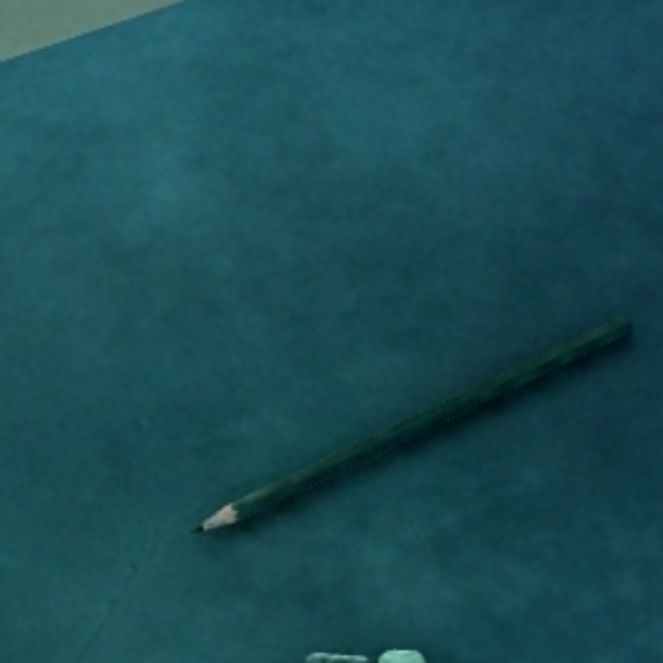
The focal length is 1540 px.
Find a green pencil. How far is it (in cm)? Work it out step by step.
Pixel: (435, 417)
Opposite edges: (190, 533), (629, 322)
Size in the image = sqrt((629 - 190)^2 + (533 - 322)^2) = 487 px
Real size: about 17.4 cm
Depth = focal length * real size / size in the image = 1540 * 17.4 / 487 = 55.0 cm
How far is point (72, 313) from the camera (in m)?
0.590
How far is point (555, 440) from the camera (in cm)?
53.1
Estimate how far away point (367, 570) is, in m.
0.512
